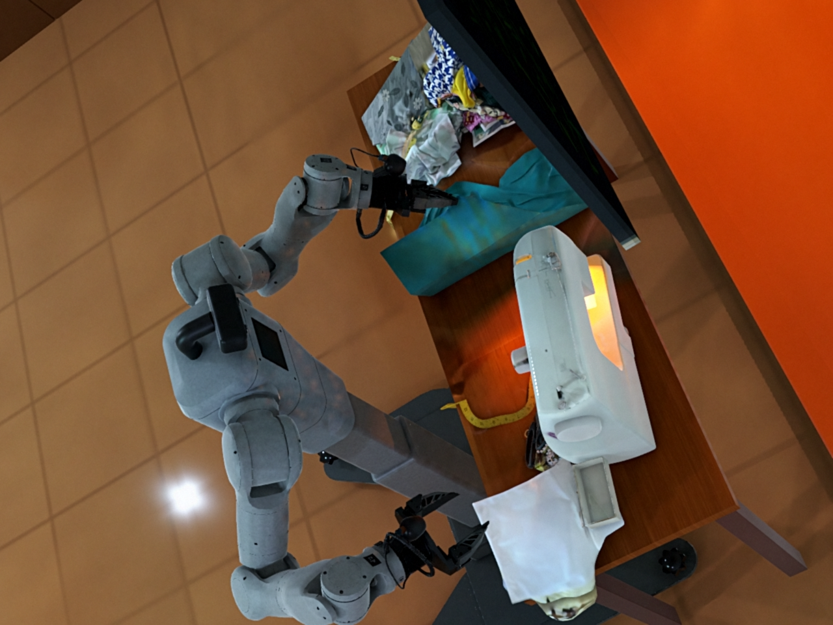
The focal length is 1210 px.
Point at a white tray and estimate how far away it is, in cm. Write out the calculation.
Location: (598, 495)
Opposite edges: (588, 460), (603, 525)
Size in pixels = sqrt((603 - 588)^2 + (525 - 460)^2) = 67 px
Physical size: about 12.0 cm
Depth = focal length * physical size / size in pixels = 1210 * 12.0 / 67 = 216.7 cm
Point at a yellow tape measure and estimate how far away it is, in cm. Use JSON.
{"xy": [482, 424], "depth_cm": 237.5}
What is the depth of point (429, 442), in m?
2.732
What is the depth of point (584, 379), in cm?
197.1
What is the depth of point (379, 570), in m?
1.924
